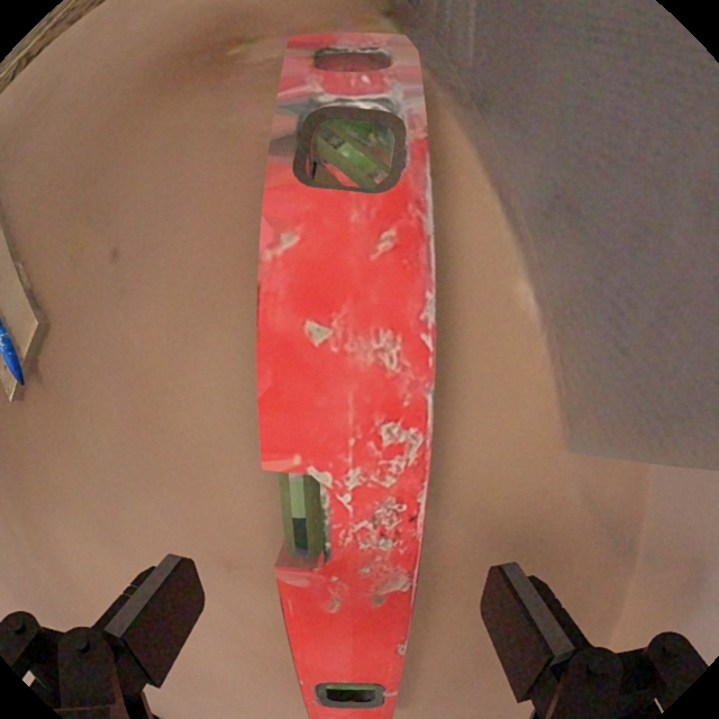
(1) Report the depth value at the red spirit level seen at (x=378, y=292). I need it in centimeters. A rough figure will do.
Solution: 10 centimeters.
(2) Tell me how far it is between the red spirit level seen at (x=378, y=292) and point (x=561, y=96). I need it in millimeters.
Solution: 104 millimeters.
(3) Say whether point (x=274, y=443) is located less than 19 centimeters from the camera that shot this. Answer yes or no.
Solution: Yes.
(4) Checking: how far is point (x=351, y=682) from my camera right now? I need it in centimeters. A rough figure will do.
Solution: 12 centimeters.
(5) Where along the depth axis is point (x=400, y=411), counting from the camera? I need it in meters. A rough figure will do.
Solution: 0.10 meters.
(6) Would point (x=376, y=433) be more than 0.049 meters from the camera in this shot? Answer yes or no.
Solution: Yes.
